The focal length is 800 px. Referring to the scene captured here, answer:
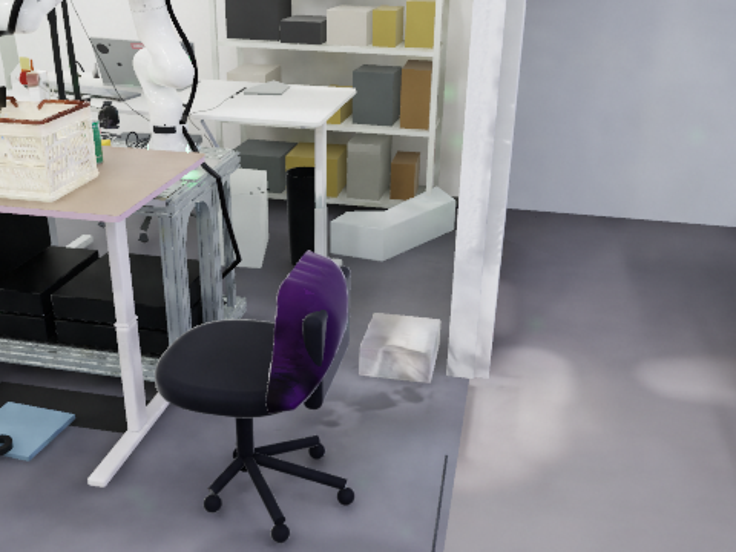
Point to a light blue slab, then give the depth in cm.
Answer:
(25, 431), 258.8 cm

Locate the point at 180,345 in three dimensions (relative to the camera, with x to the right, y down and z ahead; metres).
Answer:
(-0.523, 0.194, 2.233)

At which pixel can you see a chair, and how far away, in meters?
[207,351], 2.205 meters

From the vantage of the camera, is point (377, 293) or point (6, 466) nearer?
point (6, 466)

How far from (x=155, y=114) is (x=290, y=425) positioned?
1118 millimetres

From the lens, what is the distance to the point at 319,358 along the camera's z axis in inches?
76.99

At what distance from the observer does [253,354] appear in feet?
7.201

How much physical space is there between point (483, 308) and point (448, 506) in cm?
79.9

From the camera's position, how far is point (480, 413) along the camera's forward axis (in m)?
2.781

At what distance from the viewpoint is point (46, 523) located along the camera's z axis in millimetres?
2231

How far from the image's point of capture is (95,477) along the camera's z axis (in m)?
2.355

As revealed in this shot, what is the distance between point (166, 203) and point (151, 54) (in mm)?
468

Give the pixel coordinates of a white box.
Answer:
[413,347]

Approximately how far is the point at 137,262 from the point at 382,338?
98.0 cm

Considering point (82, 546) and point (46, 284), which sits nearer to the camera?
point (82, 546)

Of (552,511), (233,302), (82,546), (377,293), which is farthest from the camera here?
(377,293)

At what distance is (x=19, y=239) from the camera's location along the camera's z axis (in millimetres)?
2984

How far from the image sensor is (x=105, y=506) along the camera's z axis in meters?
2.300

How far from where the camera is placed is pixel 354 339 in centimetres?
325.3

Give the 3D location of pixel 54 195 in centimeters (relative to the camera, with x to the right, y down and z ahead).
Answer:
(-80.1, -20.6, 204.6)
